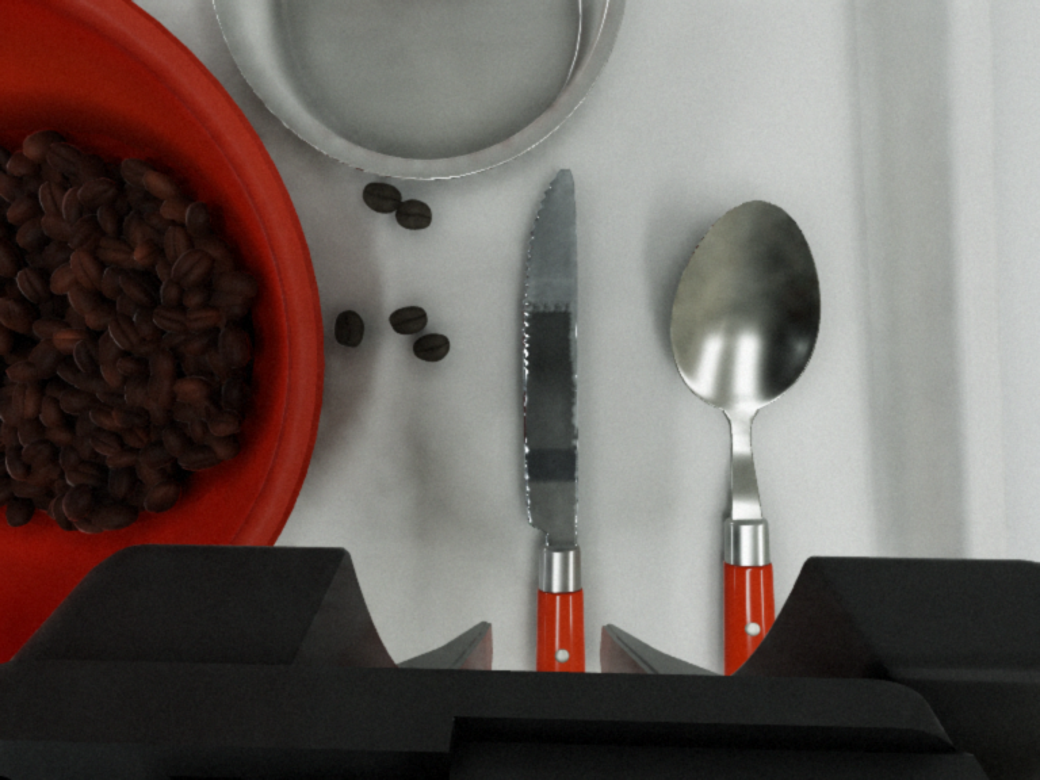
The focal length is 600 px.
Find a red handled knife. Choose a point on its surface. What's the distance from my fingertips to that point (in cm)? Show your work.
Where the fingertips would meet: pixel (546, 636), depth ≈ 15.1 cm
Red handled knife: pixel (555, 589), depth ≈ 18.3 cm
Forward = object depth - fingertip depth = 18.3 - 15.1 = 3.2 cm
Right of the fingertips ≈ 0.4 cm
Down from the fingertips ≈ -0.1 cm
Total distance = √(forward² + right² + down²) = √(3.2² + 0.4² + (-0.1)²) = 3.2 cm
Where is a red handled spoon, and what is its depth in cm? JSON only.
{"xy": [733, 306], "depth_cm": 17.5}
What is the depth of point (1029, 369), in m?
0.193
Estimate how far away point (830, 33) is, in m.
0.173
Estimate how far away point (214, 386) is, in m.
0.162
